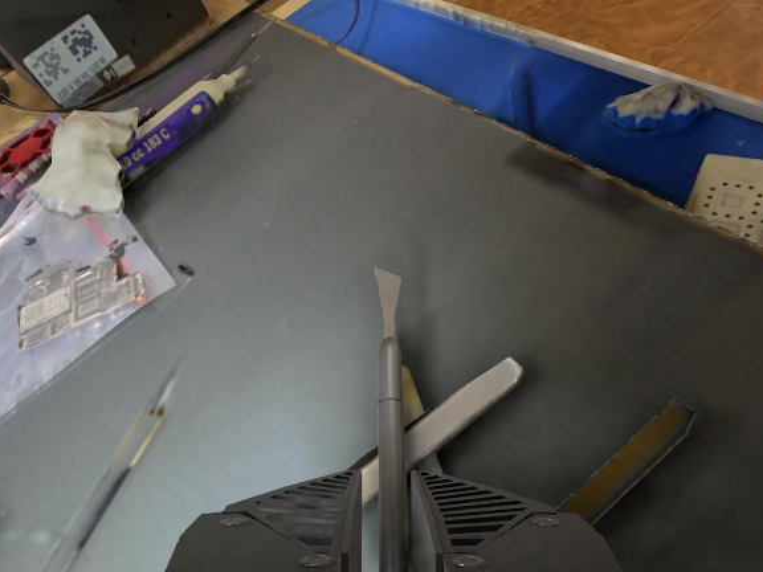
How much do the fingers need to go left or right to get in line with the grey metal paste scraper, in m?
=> right: 0.003
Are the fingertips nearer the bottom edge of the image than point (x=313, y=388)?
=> yes
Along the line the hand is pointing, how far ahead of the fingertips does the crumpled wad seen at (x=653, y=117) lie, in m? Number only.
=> 0.147
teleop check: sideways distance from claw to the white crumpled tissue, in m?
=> left: 0.147
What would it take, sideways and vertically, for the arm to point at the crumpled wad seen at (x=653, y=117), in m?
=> right: 0.147; up: 0.174
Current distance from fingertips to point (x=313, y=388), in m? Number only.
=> 0.064
